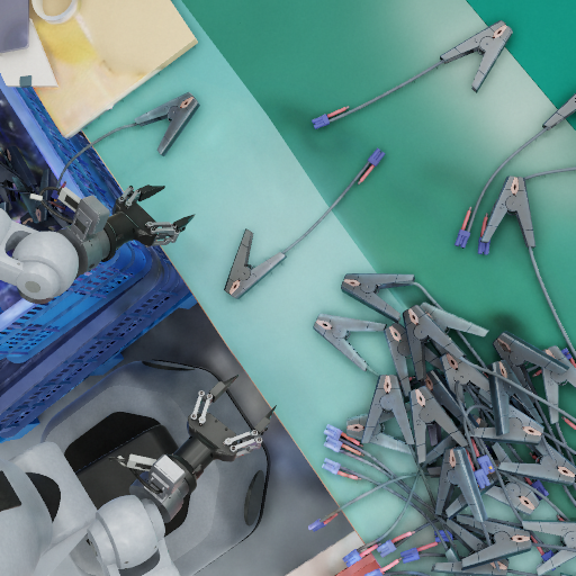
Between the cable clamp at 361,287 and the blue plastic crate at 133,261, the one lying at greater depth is the blue plastic crate.
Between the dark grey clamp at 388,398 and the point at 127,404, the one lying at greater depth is the point at 127,404.
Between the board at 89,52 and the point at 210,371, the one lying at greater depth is the point at 210,371.
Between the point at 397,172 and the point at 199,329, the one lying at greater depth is the point at 199,329.
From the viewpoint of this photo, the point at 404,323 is 1.39 meters away.
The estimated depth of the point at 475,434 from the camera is 1.34 meters.
